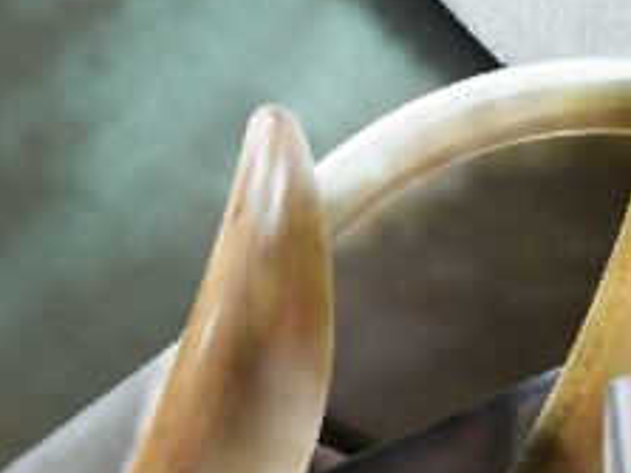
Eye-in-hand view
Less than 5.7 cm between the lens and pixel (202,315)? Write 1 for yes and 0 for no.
0
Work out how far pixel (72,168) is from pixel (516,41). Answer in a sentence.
I'd say 10.2 cm.
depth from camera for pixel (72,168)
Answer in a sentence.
The camera is 36.1 cm from pixel (72,168).
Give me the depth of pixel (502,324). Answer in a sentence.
Its depth is about 29.6 cm.
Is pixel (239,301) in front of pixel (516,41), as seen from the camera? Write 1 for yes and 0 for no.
1
